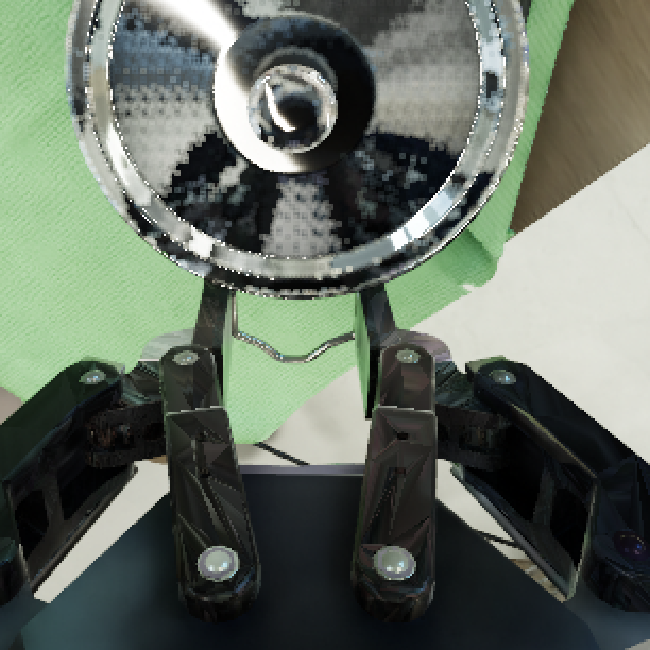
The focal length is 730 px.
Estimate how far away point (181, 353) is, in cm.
15.7
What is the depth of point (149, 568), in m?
0.111
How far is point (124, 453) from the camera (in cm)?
15.4
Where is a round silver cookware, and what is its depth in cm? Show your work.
Location: (311, 100)
Edges: (63, 64), (526, 64)
Size in pixels = 526 − 63 = 463 px
True size ≈ 9.7 cm
Distance = focal length × true size / size in pixels = 730 × 9.7 / 463 = 15.3 cm
